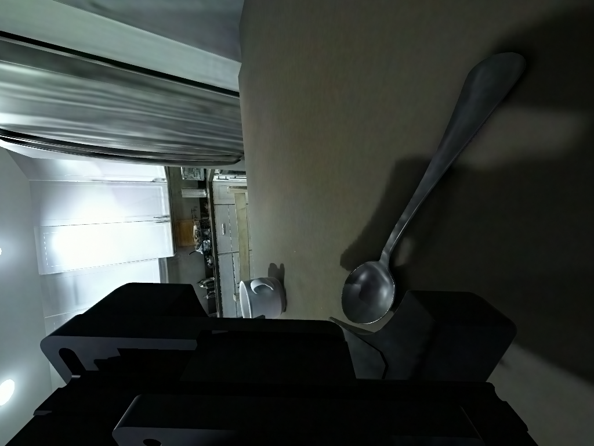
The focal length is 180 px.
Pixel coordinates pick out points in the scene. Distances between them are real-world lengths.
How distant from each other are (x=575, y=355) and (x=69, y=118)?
43.28 inches

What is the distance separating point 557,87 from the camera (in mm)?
79

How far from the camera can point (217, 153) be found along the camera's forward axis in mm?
1000

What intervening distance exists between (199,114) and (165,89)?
0.352ft

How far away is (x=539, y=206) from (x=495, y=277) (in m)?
0.041

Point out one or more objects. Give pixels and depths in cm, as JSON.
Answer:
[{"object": "metal spoon", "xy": [364, 294], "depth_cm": 17.2}, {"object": "wooden chair", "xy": [238, 202], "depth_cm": 74.3}]

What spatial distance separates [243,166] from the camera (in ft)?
4.223

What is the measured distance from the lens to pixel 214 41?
1.551 feet

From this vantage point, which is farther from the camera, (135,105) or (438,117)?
(135,105)

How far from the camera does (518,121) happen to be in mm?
89

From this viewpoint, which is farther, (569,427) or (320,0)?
(320,0)

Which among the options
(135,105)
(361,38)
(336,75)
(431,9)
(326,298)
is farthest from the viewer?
(135,105)

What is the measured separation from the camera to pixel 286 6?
0.271m

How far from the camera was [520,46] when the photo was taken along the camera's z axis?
3.42 inches

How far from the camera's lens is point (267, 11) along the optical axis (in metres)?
0.331

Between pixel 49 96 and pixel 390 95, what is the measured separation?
87.4cm

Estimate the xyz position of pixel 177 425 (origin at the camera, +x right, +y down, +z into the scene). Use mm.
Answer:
(-16, 26, 24)

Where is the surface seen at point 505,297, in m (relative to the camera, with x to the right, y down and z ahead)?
(0.112, 0.040, 0.097)
